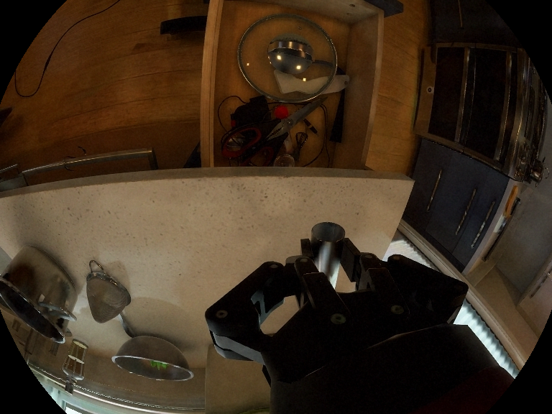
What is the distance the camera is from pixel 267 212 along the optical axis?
0.248 metres

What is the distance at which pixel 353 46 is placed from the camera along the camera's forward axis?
10.94 inches

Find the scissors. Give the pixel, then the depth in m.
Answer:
(274, 146), 0.341 m

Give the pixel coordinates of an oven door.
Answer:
(456, 72)

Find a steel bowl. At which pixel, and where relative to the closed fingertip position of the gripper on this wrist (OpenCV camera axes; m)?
(134, 353), offset (-0.319, 0.253, 0.090)

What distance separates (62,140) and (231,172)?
144.0cm

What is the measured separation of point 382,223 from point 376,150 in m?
1.207

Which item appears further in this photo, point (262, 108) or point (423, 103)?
point (423, 103)

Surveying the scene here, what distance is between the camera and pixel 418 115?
113.4cm

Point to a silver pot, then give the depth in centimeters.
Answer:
(66, 302), 18.3 centimeters

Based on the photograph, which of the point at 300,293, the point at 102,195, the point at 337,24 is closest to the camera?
the point at 300,293

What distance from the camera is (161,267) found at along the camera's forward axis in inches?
9.87

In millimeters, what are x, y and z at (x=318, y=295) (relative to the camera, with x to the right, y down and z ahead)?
(18, 38, 80)

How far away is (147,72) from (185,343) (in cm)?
117.9

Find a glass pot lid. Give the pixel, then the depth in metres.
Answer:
(289,75), 0.274 metres

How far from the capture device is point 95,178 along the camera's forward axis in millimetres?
188

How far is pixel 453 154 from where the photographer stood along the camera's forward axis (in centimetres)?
95.7

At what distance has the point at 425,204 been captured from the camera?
1265mm

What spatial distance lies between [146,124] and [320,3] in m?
1.032

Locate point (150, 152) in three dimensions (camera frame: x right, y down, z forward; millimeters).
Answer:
(-174, -76, 238)

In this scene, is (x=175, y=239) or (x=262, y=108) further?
(x=262, y=108)

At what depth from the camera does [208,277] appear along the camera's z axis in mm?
279
